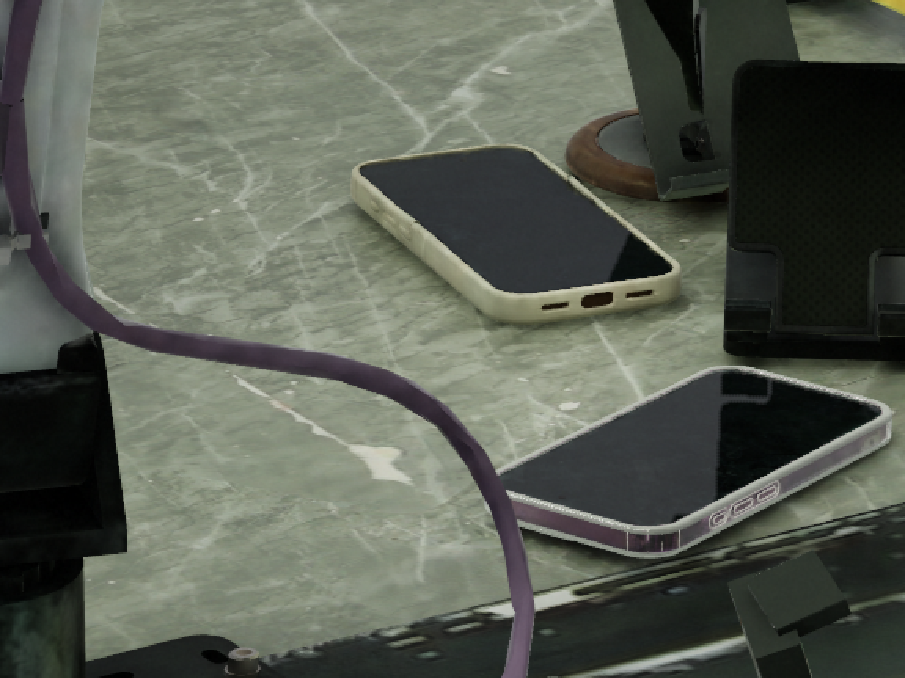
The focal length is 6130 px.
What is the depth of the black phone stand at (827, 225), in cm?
215.4
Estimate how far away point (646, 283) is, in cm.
219.5
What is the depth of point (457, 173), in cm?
229.2
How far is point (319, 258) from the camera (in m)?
2.24
